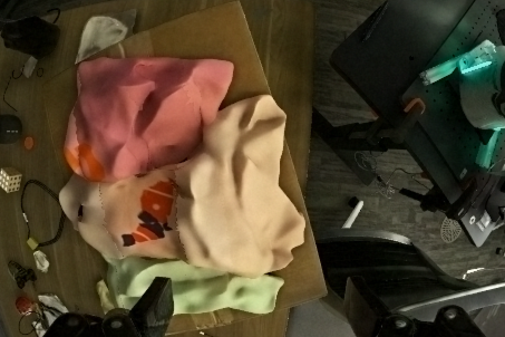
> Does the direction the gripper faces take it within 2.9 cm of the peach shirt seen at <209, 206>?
No
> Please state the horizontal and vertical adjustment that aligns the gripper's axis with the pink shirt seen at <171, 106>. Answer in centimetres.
Aligning the claw with the pink shirt seen at <171, 106> in the gripper's own frame takes 9.7 cm to the left and 11.6 cm up.
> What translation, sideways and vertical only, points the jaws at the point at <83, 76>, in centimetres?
It needs 25.3 cm to the left and 17.7 cm up.
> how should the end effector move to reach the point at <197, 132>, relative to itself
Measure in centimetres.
It needs 7.3 cm to the left, 8.7 cm up and 19.8 cm forward.
